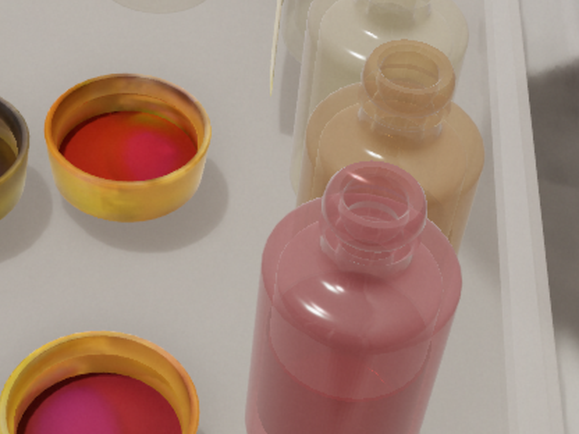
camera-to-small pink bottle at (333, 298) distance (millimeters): 173
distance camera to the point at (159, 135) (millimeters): 239
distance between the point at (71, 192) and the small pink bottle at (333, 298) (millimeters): 67
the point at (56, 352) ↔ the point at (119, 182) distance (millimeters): 33
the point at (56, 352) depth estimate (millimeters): 199
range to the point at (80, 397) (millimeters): 201
